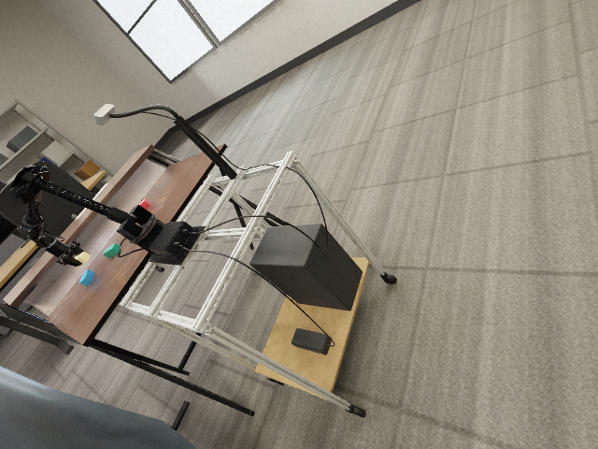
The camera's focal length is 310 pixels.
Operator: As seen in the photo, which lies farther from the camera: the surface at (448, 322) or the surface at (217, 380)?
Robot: the surface at (217, 380)
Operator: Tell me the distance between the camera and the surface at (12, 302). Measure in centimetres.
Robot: 102.6 cm
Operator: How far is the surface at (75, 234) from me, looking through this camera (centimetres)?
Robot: 116.4 cm
